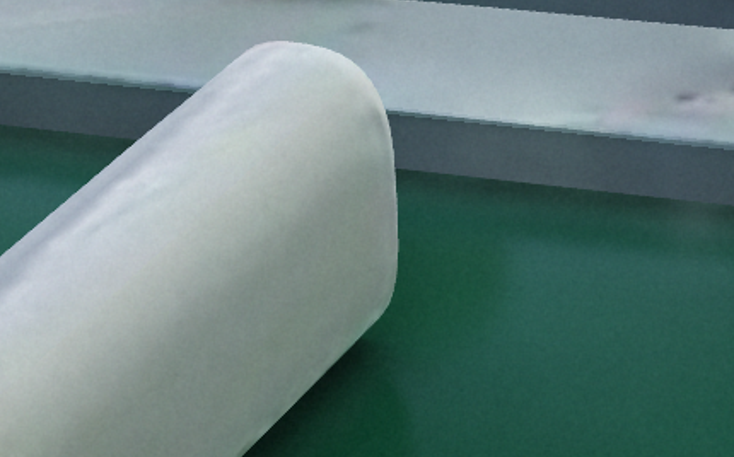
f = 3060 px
Prompt: From the camera's point of view, is the spot at <163, 144> or the spot at <596, 130> farther away?
Response: The spot at <596, 130>

Prompt: How far apart are the white fan located at <33, 452> and the spot at <494, 423> in real space, point to point?
Response: About 3.4 inches

Prompt: Which one's further back, the spot at <444, 198> or the white fan located at <33, 452>?
Response: The spot at <444, 198>

Prompt: Find the distance between the spot at <342, 62> and the camera.
Response: About 16.1 inches

Prompt: Camera distance of the spot at <337, 376>?
Response: About 16.7 inches

Prompt: The spot at <296, 280> is how far from the spot at <337, 376>?
Response: About 1.3 inches

